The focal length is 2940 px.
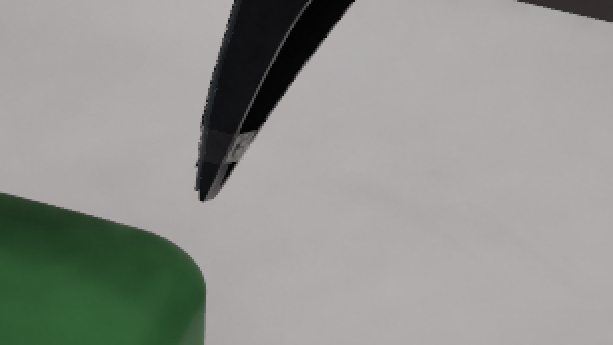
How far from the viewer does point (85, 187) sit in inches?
31.30

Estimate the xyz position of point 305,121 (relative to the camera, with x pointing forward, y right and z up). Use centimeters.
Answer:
(83.4, 0.0, 1.4)

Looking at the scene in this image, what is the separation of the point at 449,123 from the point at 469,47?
1.75 inches

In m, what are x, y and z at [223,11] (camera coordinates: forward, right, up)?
(0.882, -0.025, 0.048)

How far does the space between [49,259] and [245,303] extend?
10.9 centimetres

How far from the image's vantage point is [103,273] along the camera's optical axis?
0.658m

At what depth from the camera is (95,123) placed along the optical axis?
823 millimetres

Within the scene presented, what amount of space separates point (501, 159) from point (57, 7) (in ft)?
0.475

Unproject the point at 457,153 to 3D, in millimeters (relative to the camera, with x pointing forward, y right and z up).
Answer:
(827, 42, 5)

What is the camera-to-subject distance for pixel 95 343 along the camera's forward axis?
63.8cm

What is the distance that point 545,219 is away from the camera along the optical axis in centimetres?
80.3

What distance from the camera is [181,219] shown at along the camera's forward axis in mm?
787

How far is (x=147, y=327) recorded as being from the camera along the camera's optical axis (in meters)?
0.649

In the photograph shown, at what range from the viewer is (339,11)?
64.5 cm

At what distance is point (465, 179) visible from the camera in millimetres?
816
